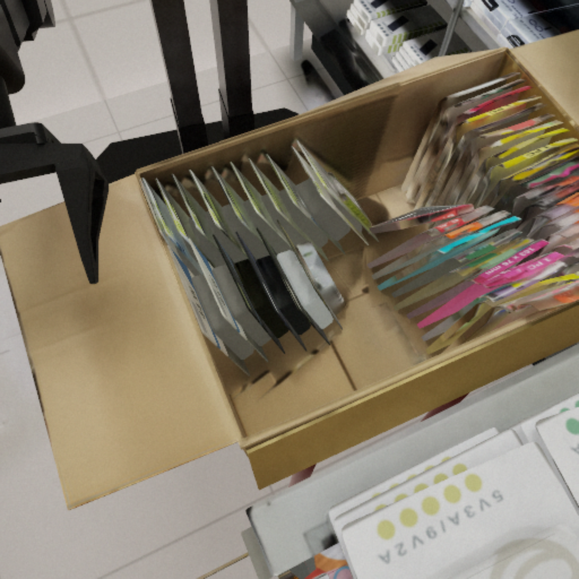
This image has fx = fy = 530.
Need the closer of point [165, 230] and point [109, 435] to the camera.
Point [109, 435], I think.
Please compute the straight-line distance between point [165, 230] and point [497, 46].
~88.1 cm
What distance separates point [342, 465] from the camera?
Around 29.5 cm.
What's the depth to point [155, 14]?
The depth is 76.8 cm.
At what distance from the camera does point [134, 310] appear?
50.0 cm.
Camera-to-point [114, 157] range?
I'd say 137.9 cm.
